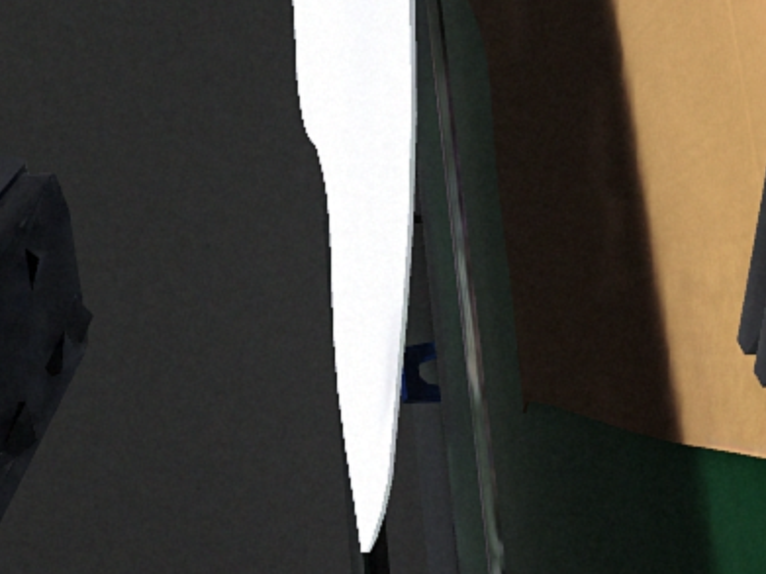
Along the gripper's pointing direction, the point at (651, 287) lies ahead of the fingertips by 14.0 inches.
For the fingers to line up with the point at (651, 287), the hand should shift 4.7 inches right.
To point right at the point at (651, 287), the image-frame shift for the gripper is down.
